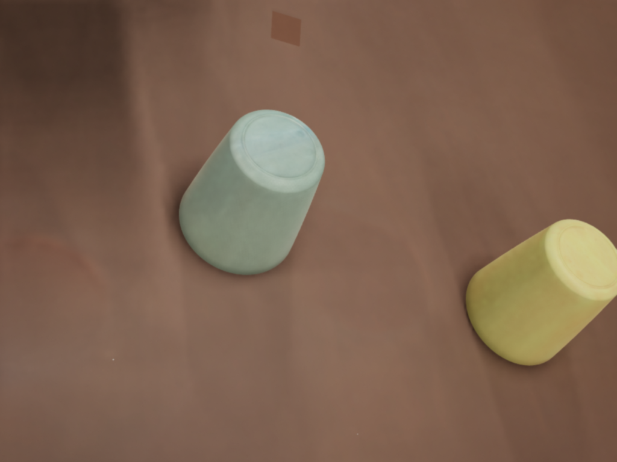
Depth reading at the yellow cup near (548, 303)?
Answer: ~52.3 cm
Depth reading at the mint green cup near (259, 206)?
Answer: ~47.7 cm
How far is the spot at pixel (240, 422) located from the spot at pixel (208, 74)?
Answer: ~25.3 cm
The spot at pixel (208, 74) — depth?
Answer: ~60.2 cm
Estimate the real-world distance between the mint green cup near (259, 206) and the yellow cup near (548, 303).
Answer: ~18.9 cm
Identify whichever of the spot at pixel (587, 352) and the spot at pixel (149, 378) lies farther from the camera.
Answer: the spot at pixel (587, 352)
